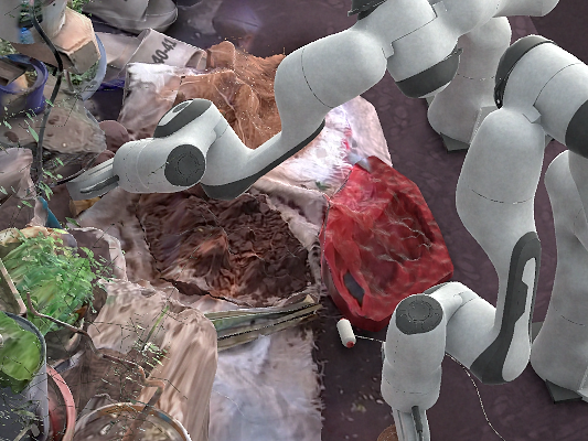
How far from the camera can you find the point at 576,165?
3.285 metres

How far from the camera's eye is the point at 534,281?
126.30 inches

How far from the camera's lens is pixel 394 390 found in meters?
3.296

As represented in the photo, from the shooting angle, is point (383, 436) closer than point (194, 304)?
Yes

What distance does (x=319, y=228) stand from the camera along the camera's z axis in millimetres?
3775

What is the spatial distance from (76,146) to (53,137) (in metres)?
0.041

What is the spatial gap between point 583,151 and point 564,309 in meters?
0.483

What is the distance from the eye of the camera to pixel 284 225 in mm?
3762

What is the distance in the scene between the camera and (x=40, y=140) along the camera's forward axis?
3645mm

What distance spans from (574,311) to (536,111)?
1.625ft

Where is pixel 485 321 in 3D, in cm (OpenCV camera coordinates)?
(28.1, 14.8, 325.8)

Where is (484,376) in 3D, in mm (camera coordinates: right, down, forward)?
(279, 228, 3250)

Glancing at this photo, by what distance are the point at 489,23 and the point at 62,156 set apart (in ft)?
2.572

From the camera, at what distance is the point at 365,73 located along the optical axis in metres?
3.480

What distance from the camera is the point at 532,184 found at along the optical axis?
3.132 m

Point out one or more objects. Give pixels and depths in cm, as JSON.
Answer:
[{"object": "red bag", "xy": [385, 250], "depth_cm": 377.2}]
